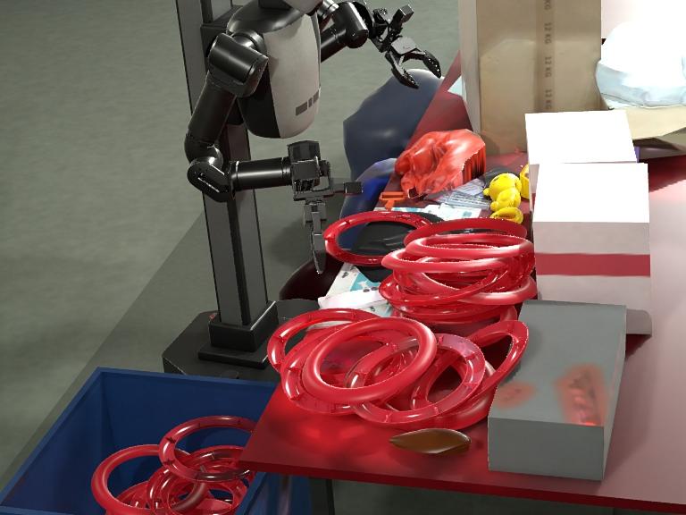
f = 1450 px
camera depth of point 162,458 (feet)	12.4
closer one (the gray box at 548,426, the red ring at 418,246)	gray box
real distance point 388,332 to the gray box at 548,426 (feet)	1.8
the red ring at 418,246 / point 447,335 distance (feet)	0.9
